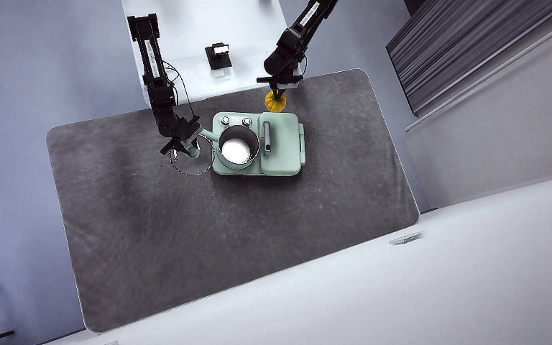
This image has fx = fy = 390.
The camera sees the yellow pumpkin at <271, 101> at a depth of 1.44 m.
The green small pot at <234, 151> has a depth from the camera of 1.54 m.
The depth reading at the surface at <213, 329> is 0.69 m.
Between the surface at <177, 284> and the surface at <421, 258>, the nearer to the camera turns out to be the surface at <421, 258>.
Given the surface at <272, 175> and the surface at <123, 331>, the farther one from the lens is the surface at <272, 175>.
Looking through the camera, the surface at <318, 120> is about 1.72 m away.
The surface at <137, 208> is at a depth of 1.46 m.
